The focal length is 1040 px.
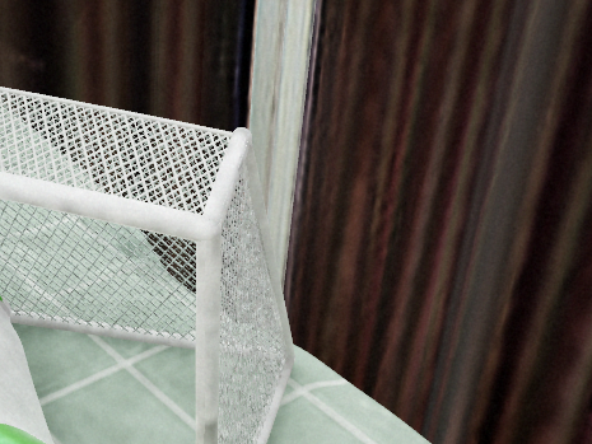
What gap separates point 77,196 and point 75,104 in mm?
36

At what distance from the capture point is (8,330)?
0.333 meters

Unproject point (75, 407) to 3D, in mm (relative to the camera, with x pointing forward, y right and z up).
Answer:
(338, -71, -60)

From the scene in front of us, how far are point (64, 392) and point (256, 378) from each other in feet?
0.240

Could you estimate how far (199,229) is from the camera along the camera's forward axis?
21.9 cm

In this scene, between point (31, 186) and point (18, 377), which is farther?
point (18, 377)

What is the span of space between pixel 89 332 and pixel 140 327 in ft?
0.059

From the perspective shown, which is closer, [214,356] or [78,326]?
[214,356]

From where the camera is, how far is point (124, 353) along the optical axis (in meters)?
0.362

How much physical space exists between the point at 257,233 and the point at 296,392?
9.2cm

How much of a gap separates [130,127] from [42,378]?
0.421ft

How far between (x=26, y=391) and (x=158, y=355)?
72 millimetres

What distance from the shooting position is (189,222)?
219mm

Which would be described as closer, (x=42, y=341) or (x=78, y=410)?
(x=78, y=410)

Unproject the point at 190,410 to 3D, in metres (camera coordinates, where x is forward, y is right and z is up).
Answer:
(0.341, -0.034, -0.062)

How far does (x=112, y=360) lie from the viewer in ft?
1.174

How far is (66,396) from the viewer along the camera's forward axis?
0.342m

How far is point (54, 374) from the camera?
350mm

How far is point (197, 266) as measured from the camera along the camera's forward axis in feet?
0.735

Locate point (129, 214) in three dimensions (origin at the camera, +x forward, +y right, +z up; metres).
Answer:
(0.221, -0.035, 0.002)

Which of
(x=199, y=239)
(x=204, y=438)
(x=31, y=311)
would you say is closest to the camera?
(x=199, y=239)

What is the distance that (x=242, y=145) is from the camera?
9.44 inches

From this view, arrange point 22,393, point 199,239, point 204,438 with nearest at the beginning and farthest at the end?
point 199,239 → point 204,438 → point 22,393
